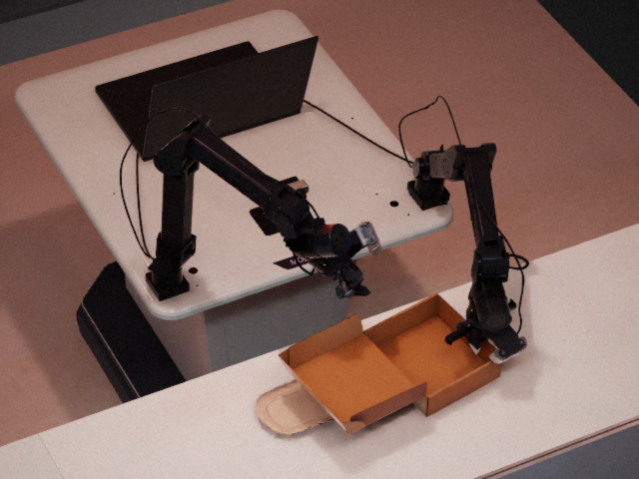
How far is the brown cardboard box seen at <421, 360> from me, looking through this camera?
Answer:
437 centimeters
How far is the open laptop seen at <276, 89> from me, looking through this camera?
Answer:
478 centimeters
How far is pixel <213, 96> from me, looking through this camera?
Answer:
468 centimeters
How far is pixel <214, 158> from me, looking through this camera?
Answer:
415 centimeters
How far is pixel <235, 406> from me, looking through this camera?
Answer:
426 centimeters
